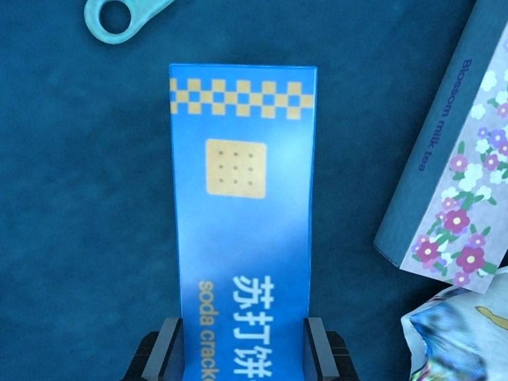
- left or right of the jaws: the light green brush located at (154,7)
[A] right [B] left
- [B] left
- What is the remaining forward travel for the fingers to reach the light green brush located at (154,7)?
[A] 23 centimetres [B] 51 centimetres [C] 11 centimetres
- [C] 11 centimetres
